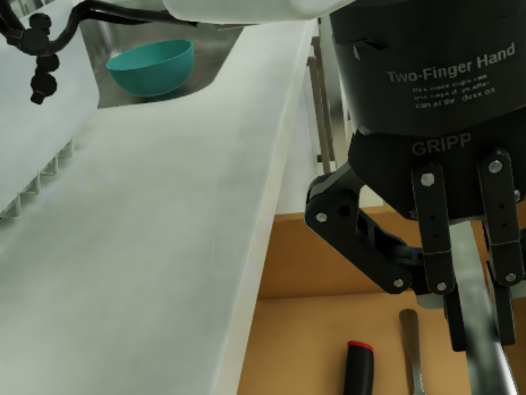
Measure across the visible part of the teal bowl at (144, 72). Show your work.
Real size ≈ 15.4 cm
Edge pixels: (113, 79), (193, 59)
Apparent size = √((193 − 113)² + (79 − 59)²) = 82 px
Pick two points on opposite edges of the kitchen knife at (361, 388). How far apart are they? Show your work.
Real size ≈ 2.3 cm
Edge pixels: (343, 387), (372, 389)
Apparent size = √((372 − 343)² + (389 − 387)²) = 29 px
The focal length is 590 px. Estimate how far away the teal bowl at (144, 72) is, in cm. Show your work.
Depth = focal length × real size / apparent size = 590 × 15.4 / 82 = 110.8 cm
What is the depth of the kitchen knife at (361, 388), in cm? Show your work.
Depth = focal length × real size / apparent size = 590 × 2.3 / 29 = 46.8 cm
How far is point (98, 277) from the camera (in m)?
0.393
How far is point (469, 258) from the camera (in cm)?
33.9
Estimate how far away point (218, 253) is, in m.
0.396
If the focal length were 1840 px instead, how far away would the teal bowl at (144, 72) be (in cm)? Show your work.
Depth = focal length × real size / apparent size = 1840 × 15.4 / 82 = 345.6 cm
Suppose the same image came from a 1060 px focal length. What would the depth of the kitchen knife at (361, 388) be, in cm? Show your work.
Depth = focal length × real size / apparent size = 1060 × 2.3 / 29 = 84.1 cm
